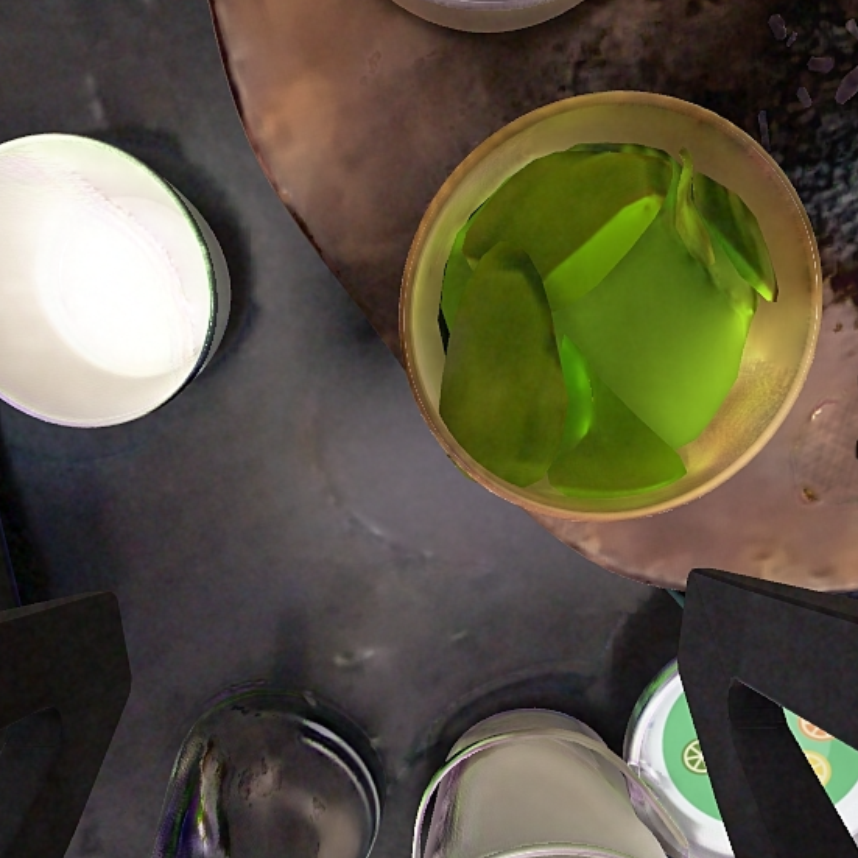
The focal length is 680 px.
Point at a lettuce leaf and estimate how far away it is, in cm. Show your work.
Pixel: (519, 366)
Edges: (491, 473), (527, 254)
Span in the image = √((527 - 491)² + (473 - 254)²) = 222 px
True span ≈ 6.2 cm
Depth = focal length × true span / span in the image = 680 × 6.2 / 222 = 19.0 cm
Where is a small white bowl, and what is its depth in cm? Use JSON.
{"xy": [50, 226], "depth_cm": 29.8}
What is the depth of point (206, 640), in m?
0.37
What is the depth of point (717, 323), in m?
0.20
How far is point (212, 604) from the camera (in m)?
0.36
